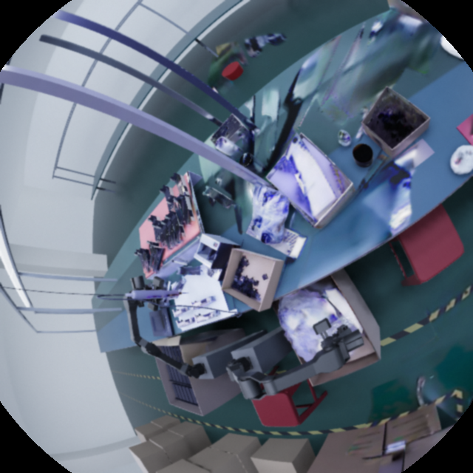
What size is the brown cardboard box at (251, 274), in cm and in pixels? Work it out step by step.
Actual size ≈ 20.8 cm
Opposite edges: (244, 303), (258, 253)
Size in pixels = √((258 − 244)² + (303 − 253)²) = 52 px
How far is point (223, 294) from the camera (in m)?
0.919
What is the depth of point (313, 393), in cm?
96.3
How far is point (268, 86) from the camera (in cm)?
89.8
